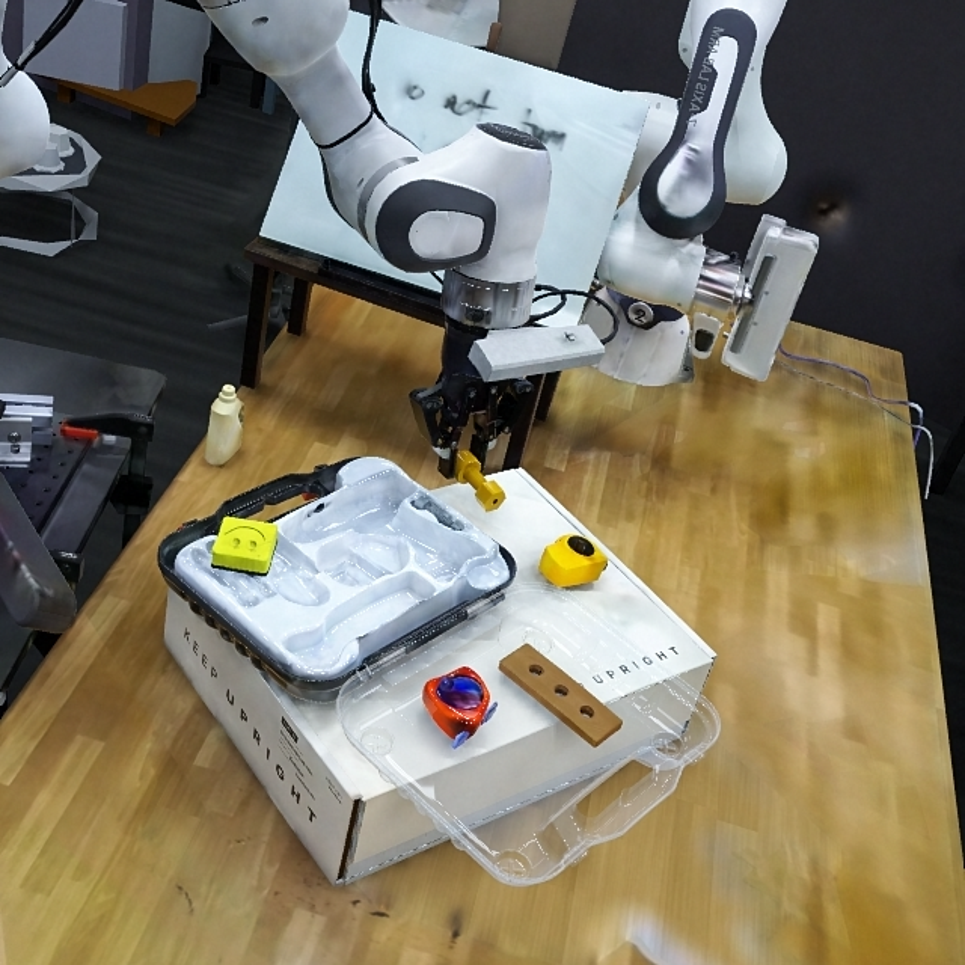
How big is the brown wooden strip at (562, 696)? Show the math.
Physical size ≈ 11.9 cm
Edges: (509, 652), (610, 735)
Size in the image = √((610 − 509)² + (735 − 652)²) = 131 px
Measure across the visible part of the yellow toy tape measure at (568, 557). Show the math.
Physical size ≈ 5.7 cm
Edges: (553, 542), (592, 581)
Size in the image = √((592 − 553)² + (581 − 542)²) = 55 px
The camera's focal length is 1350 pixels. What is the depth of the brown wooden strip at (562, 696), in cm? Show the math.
Depth = focal length × physical size ÷ size in the image = 1350 × 11.9 ÷ 131 = 122.6 cm
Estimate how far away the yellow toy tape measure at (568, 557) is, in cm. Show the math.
Depth = focal length × physical size ÷ size in the image = 1350 × 5.7 ÷ 55 = 139.9 cm
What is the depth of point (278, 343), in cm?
183.8
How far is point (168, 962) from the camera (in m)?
1.059
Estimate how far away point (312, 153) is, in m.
1.635
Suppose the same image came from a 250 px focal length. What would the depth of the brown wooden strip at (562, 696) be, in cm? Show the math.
Depth = focal length × physical size ÷ size in the image = 250 × 11.9 ÷ 131 = 22.7 cm
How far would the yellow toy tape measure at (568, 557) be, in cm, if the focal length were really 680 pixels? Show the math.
Depth = focal length × physical size ÷ size in the image = 680 × 5.7 ÷ 55 = 70.5 cm
